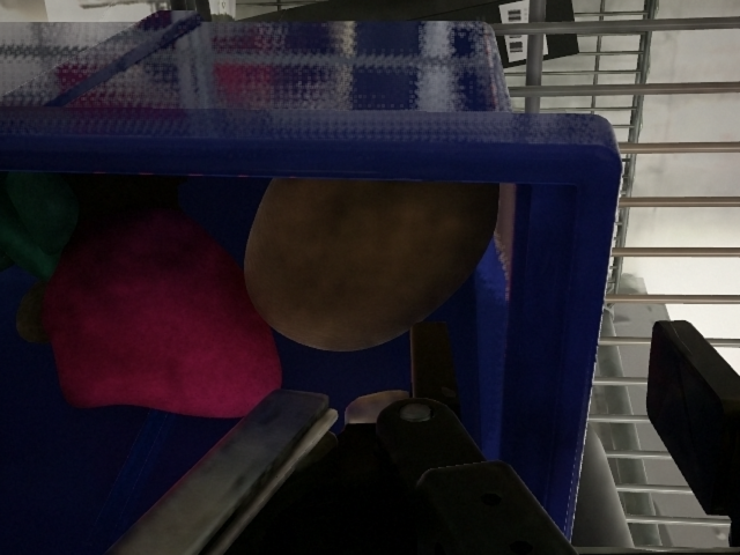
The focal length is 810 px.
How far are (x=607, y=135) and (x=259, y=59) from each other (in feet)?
0.34

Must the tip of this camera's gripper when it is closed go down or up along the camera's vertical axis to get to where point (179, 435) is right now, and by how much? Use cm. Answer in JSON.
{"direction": "down", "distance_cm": 3.0}

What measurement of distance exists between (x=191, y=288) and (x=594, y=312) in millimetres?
131

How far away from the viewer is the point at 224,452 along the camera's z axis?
0.11m

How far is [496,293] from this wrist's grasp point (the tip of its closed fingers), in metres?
0.02

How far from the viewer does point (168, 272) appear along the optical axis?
23.1 centimetres

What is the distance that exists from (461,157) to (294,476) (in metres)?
0.05

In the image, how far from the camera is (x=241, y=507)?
0.10 meters

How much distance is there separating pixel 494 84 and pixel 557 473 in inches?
3.25

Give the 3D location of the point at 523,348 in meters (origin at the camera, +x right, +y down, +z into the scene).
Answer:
(0.028, 0.013, 0.149)

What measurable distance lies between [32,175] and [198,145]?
4.31 inches

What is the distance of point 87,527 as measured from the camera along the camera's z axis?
0.22 m

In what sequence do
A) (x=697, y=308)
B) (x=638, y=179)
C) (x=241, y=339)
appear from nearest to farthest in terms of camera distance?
(x=241, y=339) < (x=638, y=179) < (x=697, y=308)

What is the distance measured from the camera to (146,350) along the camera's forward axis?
22.7cm

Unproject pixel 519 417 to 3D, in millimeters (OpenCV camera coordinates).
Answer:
(29, 27, 157)

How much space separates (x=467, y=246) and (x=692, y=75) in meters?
0.91

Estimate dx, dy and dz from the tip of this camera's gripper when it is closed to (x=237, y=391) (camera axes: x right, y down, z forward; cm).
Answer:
(-7.6, 1.6, 6.9)

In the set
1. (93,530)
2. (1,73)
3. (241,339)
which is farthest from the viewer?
(241,339)

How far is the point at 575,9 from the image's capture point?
0.95 m

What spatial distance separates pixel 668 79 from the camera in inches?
38.66

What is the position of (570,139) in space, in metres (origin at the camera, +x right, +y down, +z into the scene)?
(0.031, -0.022, 0.126)

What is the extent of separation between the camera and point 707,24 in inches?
9.46

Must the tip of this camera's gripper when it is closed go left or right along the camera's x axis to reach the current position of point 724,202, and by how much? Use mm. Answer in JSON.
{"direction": "right", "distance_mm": 82}

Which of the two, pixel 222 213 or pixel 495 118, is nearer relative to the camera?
pixel 495 118

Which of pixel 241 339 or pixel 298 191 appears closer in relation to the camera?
pixel 298 191

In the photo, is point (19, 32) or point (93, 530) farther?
point (19, 32)

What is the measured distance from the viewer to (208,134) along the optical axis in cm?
13.3
